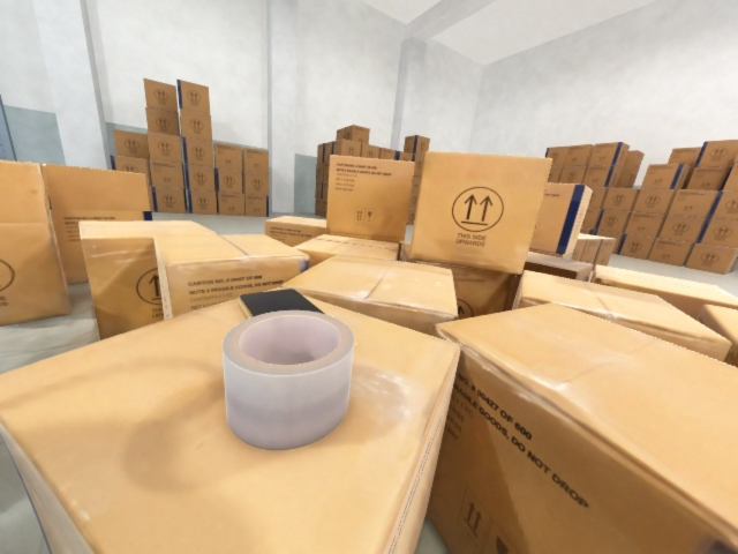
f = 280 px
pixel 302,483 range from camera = 0.170 m
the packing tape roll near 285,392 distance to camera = 0.177 m
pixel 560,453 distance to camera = 0.262 m
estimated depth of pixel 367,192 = 1.096 m
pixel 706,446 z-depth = 0.245 m
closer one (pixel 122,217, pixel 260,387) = pixel 260,387
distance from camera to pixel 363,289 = 0.557 m
